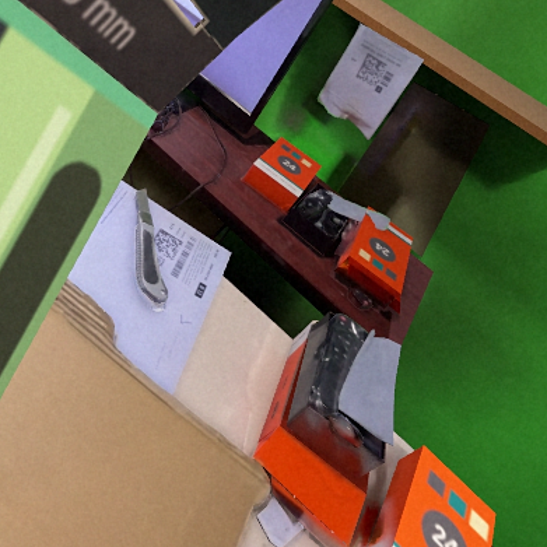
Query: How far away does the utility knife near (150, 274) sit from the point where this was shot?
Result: about 622 millimeters
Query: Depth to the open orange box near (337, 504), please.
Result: about 573 millimeters
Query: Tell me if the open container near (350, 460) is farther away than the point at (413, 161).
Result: no
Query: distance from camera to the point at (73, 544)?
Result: about 428 millimeters
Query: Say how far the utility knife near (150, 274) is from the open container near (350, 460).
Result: about 287 millimeters
